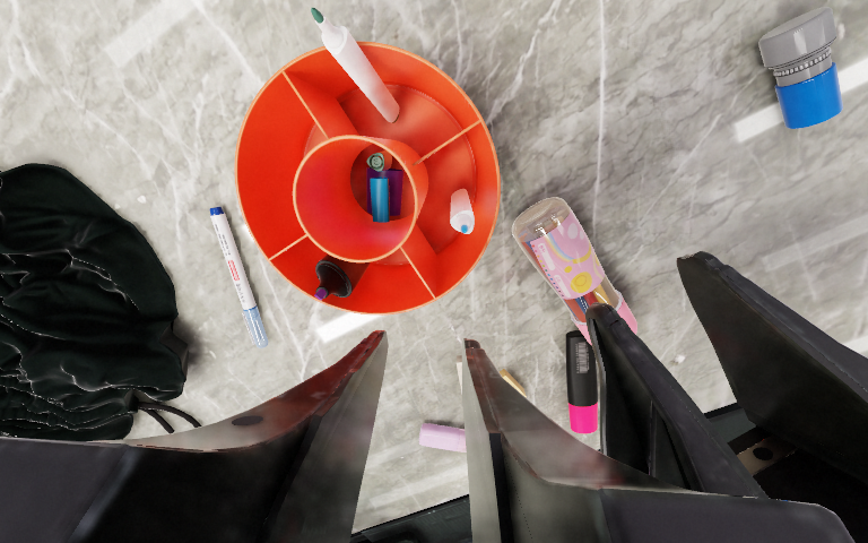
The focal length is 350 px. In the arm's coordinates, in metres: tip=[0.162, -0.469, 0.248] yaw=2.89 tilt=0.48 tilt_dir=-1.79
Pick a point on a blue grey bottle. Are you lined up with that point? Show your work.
Blue grey bottle: at (808, 42)
Spot straight below the gripper: (437, 235)
Error right in the picture: about 0.222 m
Error up in the picture: about 0.131 m
Picture right, in the arm's axes = (cos(yaw), sin(yaw)) = (cos(2.89), sin(2.89)) = (-0.969, 0.249)
Picture up, in the arm's axes = (-sin(yaw), cos(yaw)) = (-0.249, -0.969)
Move = error right * picture right + error up * picture up = 0.222 * (-0.969, 0.249) + 0.131 * (-0.249, -0.969) = (-0.248, -0.072) m
New position = tip + move = (0.162, -0.469) + (-0.248, -0.072) = (-0.086, -0.541) m
Length of the move = sqrt((-0.248)^2 + (-0.072)^2) = 0.258 m
Lined up (within 0.02 m)? 0.258 >= 0.02, so no
